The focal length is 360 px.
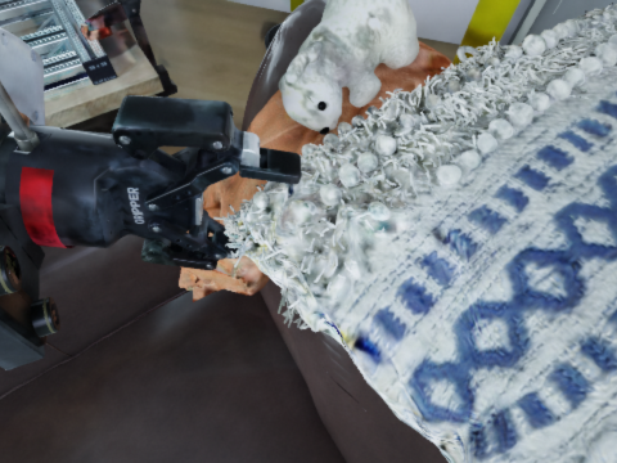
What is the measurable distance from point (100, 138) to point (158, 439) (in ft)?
1.567

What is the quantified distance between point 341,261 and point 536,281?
0.342 feet

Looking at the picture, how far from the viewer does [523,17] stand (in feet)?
5.529

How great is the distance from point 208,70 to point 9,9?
3.931 feet

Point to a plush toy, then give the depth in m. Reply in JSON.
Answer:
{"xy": [356, 26], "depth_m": 0.346}

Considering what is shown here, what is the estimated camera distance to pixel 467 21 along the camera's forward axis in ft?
5.856

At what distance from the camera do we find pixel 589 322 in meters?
0.180

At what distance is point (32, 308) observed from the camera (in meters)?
0.207

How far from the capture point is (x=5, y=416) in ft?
1.864

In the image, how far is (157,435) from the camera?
20.56 inches

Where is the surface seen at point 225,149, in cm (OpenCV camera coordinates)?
(-4.5, -4.4, 19.4)

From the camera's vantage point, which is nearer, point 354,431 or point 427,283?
point 427,283

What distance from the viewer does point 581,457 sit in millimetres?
164

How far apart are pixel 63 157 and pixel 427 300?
219 millimetres

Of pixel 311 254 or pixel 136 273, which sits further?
pixel 136 273

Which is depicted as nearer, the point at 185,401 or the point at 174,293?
the point at 185,401

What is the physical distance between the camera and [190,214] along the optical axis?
24.4 cm

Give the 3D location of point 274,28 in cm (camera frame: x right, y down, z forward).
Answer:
(-17.5, -103.5, 184.2)
